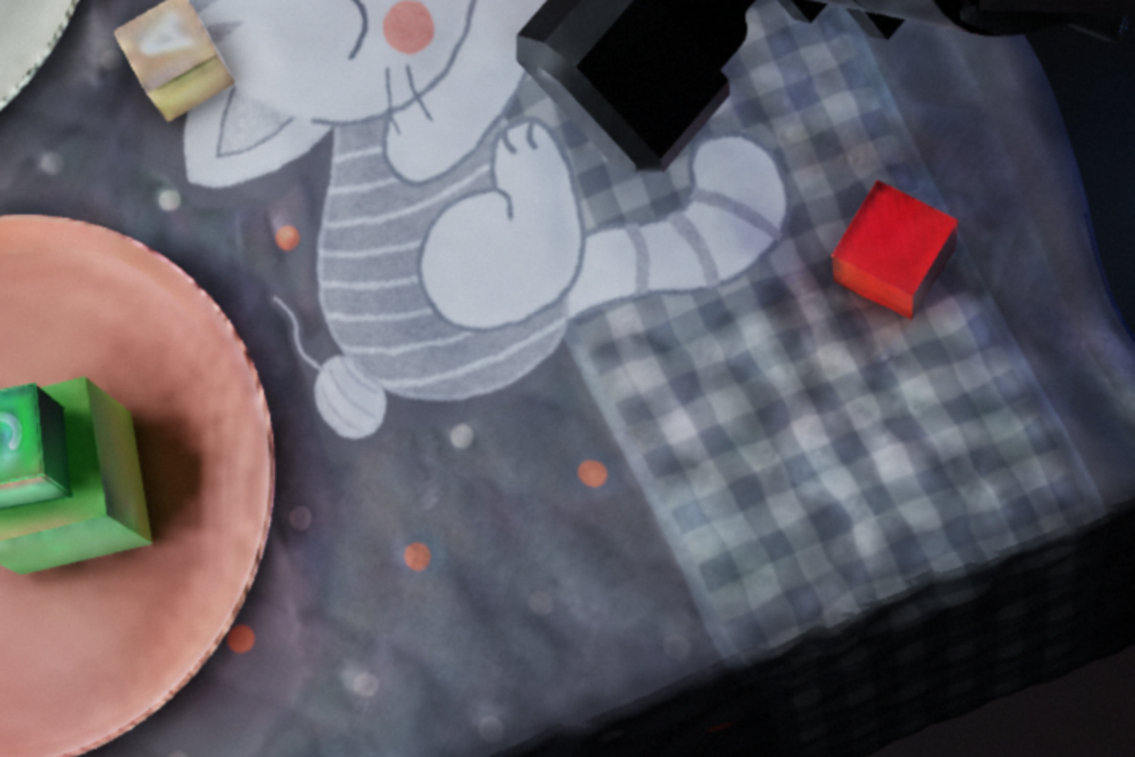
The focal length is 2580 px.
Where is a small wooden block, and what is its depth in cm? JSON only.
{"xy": [186, 72], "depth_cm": 91.8}
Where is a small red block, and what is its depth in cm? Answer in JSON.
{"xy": [887, 226], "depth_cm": 84.9}
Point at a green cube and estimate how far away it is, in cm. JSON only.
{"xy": [89, 434], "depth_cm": 86.1}
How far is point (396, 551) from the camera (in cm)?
88.0
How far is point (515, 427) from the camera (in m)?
0.886
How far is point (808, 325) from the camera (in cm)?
87.4
